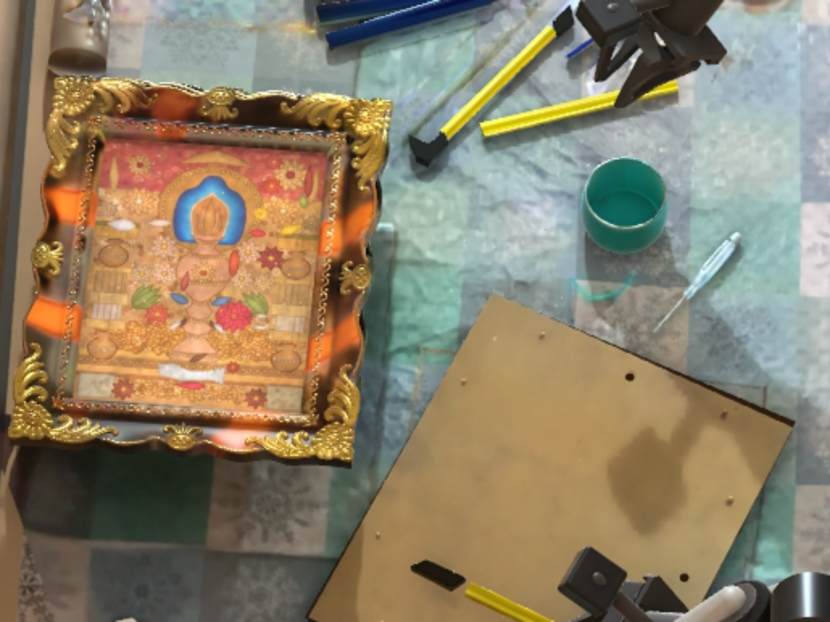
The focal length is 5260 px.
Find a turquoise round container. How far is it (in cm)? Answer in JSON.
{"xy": [619, 211], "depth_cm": 462.7}
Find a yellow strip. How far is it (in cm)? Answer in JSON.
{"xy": [502, 126], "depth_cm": 465.8}
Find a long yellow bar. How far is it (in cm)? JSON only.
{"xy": [435, 147], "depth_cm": 464.2}
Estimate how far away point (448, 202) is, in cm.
463.2
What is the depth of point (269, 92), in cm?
456.6
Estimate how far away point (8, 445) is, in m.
4.514
